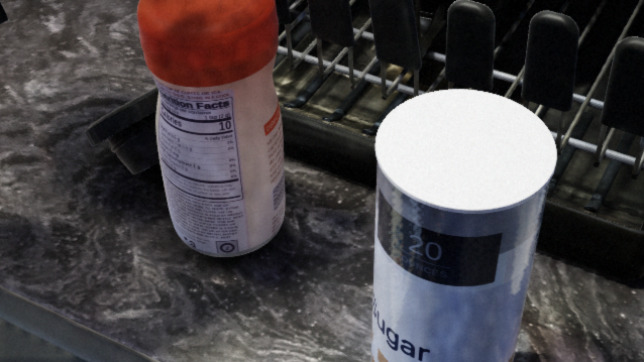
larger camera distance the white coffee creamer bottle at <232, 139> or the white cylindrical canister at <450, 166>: The white coffee creamer bottle
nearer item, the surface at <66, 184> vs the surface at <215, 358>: The surface at <215, 358>
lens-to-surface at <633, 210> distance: 61 centimeters
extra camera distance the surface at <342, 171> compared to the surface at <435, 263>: 24 centimeters
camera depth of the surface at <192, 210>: 57 centimeters
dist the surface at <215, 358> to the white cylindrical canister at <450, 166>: 22 centimeters
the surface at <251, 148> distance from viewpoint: 54 centimeters
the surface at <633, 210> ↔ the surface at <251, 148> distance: 25 centimeters
